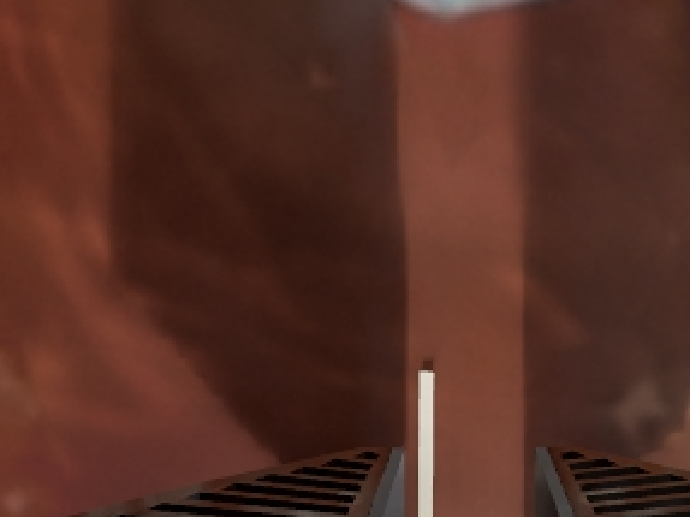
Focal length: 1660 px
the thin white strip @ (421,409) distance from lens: 17.8 centimeters
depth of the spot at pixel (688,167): 17.8 centimeters
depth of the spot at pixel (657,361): 17.9 centimeters
